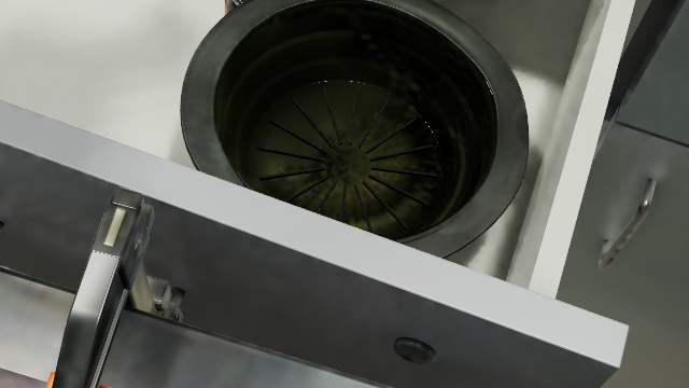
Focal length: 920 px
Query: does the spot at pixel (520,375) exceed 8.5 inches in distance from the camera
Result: Yes.
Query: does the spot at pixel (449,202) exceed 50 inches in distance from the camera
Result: No.
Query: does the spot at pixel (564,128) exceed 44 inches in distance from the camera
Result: No.
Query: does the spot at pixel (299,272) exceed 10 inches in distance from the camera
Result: Yes.
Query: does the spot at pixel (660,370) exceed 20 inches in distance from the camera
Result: Yes.
